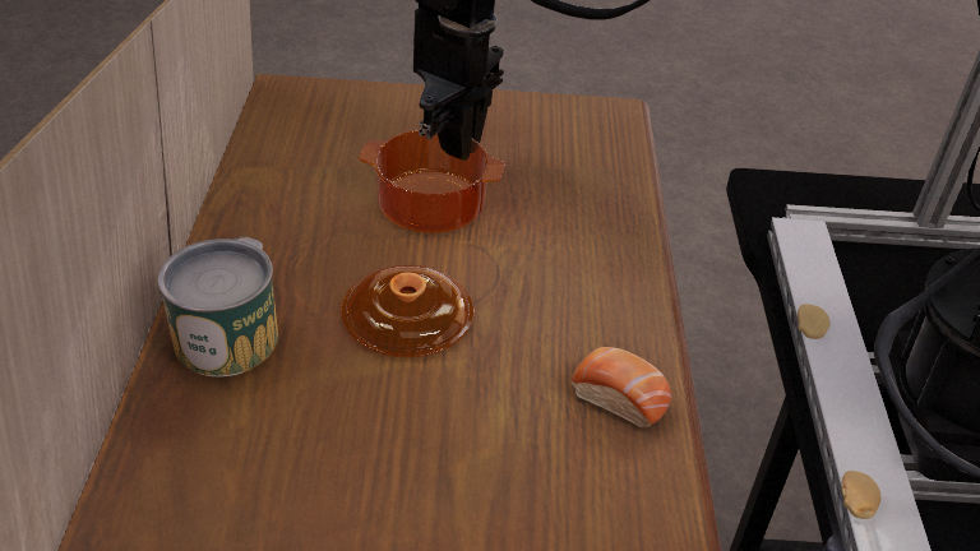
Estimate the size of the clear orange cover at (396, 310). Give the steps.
Actual size ≈ 8.8 cm
Edges: (341, 310), (474, 310)
Size in pixels = 474 - 341 = 133 px
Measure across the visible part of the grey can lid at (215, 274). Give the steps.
Actual size ≈ 6.7 cm
Edges: (158, 282), (272, 268)
Size in pixels = sqrt((272 - 158)^2 + (282 - 268)^2) = 115 px
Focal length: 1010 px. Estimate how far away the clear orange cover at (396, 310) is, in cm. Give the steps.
Depth = focal length * actual size / size in pixels = 1010 * 8.8 / 133 = 66.8 cm
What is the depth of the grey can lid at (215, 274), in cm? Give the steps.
Depth = focal length * actual size / size in pixels = 1010 * 6.7 / 115 = 58.8 cm
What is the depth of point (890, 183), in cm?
88.9
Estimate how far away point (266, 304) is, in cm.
60.8
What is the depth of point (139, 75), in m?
0.598
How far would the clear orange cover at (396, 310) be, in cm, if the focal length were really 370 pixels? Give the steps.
Depth = focal length * actual size / size in pixels = 370 * 8.8 / 133 = 24.5 cm
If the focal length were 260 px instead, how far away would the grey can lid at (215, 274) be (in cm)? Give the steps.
Depth = focal length * actual size / size in pixels = 260 * 6.7 / 115 = 15.1 cm
